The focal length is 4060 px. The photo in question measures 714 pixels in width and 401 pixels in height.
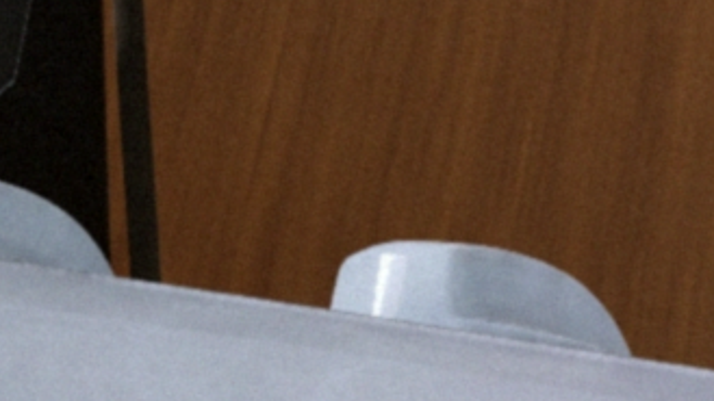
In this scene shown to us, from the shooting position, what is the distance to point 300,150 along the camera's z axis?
172.9 cm

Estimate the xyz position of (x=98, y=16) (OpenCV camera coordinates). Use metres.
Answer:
(-0.070, -0.050, 1.094)

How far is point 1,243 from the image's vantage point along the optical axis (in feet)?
1.789

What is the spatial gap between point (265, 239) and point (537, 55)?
0.159 meters

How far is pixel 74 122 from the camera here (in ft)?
3.687

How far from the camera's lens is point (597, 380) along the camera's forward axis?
1.564 feet

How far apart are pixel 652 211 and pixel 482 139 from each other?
81 mm

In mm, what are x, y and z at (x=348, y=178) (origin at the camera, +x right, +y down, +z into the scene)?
(-4, -9, 1719)

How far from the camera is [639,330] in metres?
1.669

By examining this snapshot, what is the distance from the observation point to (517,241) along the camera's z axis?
169.9 cm

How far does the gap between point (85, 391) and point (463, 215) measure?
1.237m

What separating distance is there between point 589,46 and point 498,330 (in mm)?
1255

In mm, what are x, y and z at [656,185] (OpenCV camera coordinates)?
(127, -6, 1721)

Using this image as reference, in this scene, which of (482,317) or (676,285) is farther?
(676,285)

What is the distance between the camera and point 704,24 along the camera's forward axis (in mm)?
1782

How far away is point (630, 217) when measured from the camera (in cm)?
170.9

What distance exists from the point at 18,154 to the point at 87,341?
0.658 meters

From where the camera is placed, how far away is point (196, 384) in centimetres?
47.4
